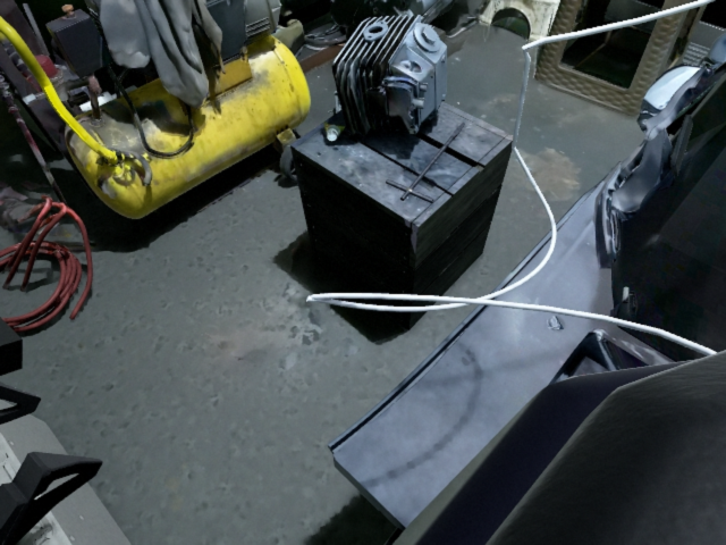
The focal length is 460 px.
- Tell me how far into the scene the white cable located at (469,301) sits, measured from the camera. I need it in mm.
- 298 millimetres
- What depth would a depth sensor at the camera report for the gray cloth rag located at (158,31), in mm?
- 819 millimetres
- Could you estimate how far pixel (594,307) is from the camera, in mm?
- 568 millimetres
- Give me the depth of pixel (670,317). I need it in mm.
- 520 millimetres
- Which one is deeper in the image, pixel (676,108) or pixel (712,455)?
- pixel (676,108)
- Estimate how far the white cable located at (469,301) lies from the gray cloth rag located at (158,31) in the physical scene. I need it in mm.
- 809 millimetres
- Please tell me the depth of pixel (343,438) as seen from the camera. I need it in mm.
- 539 millimetres
